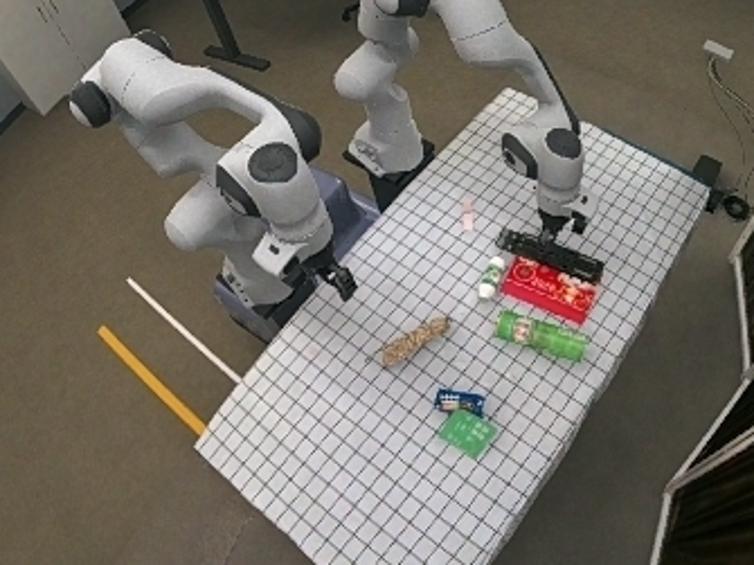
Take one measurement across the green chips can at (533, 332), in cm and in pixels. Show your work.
Real size: about 20.1 cm
Edges: (496, 321), (585, 349)
Size in the image = sqrt((585 - 496)^2 + (349 - 321)^2) = 93 px
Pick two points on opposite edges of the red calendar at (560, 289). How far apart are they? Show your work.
Real size: about 20.6 cm
Edges: (511, 269), (591, 303)
Size in the image = sqrt((591 - 511)^2 + (303 - 269)^2) = 87 px
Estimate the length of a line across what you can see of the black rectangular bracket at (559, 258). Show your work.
Real size: about 26.3 cm
Edges: (500, 235), (600, 275)
Size in the image = sqrt((600 - 500)^2 + (275 - 235)^2) = 108 px
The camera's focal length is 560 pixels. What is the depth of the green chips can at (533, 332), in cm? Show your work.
Distance from the camera = focal length * real size / size in the image = 560 * 20.1 / 93 = 121.0 cm
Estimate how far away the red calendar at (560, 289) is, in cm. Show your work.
Distance from the camera = focal length * real size / size in the image = 560 * 20.6 / 87 = 132.6 cm
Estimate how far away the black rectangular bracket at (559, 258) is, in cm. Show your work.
Distance from the camera = focal length * real size / size in the image = 560 * 26.3 / 108 = 136.4 cm
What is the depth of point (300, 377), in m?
1.27
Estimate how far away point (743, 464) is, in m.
1.12
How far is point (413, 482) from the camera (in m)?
1.15
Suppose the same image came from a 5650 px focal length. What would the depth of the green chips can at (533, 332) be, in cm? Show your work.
Distance from the camera = focal length * real size / size in the image = 5650 * 20.1 / 93 = 1221.1 cm
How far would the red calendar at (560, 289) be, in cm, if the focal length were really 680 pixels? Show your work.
Distance from the camera = focal length * real size / size in the image = 680 * 20.6 / 87 = 161.0 cm
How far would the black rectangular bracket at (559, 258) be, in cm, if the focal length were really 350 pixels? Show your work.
Distance from the camera = focal length * real size / size in the image = 350 * 26.3 / 108 = 85.2 cm
